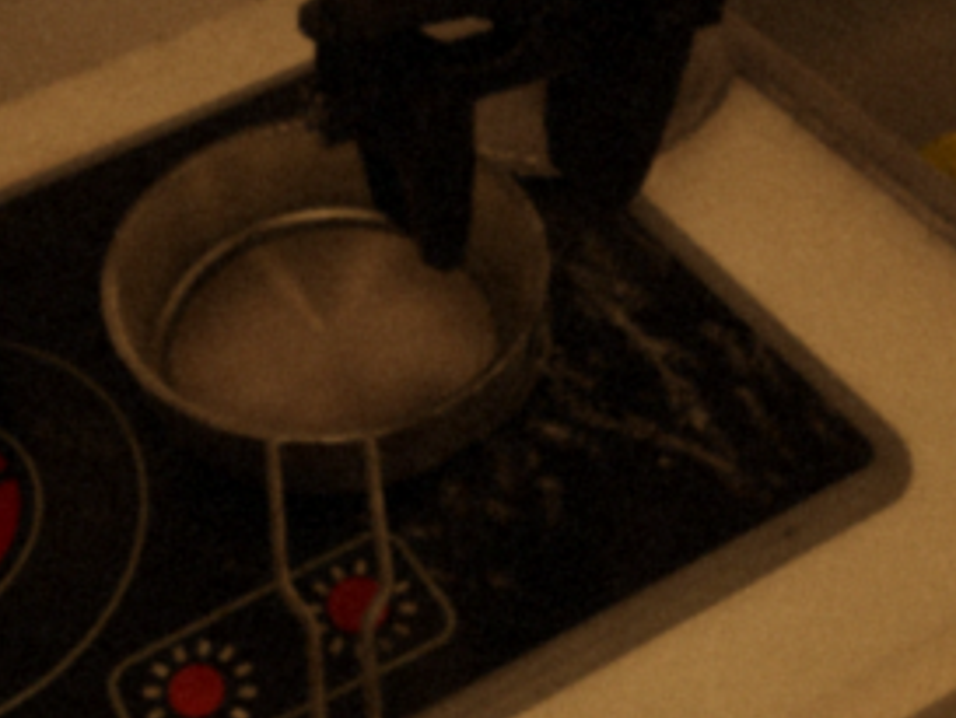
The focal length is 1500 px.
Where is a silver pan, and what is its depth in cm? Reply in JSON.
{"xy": [236, 366], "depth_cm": 34.9}
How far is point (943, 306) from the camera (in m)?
0.344
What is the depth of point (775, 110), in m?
0.394
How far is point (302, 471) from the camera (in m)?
0.311
